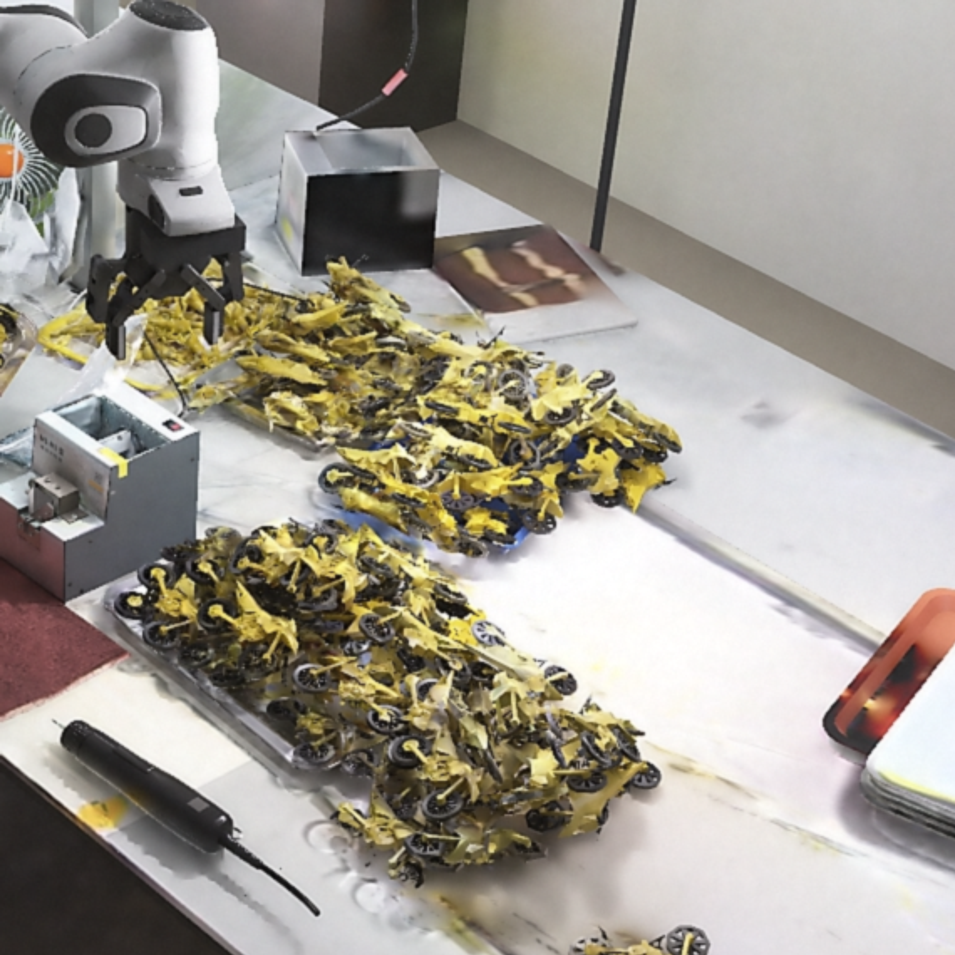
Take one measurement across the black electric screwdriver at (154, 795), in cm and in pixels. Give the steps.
Actual span: about 4.0 cm
Edges: (144, 810), (170, 774)
Span in pixels = sqrt((170 - 144)^2 + (810 - 774)^2) = 44 px
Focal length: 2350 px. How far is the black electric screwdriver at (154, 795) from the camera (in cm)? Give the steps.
Distance from the camera = focal length * actual span / span in pixels = 2350 * 4.0 / 44 = 213.6 cm
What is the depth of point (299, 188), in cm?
297.4
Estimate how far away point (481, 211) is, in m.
3.226
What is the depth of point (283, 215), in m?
3.056
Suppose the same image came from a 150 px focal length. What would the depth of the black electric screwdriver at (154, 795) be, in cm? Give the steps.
Distance from the camera = focal length * actual span / span in pixels = 150 * 4.0 / 44 = 13.6 cm
